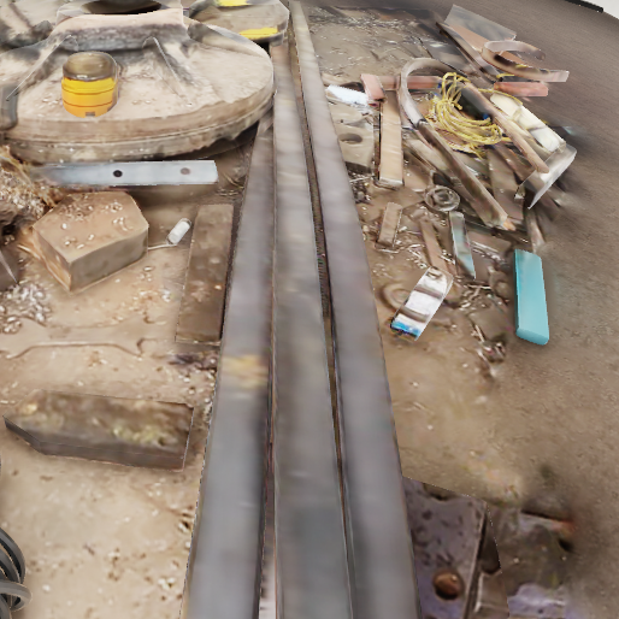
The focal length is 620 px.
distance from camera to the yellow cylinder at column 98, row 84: 0.488 meters
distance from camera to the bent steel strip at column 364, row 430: 0.267 meters
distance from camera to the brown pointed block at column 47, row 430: 0.351 meters
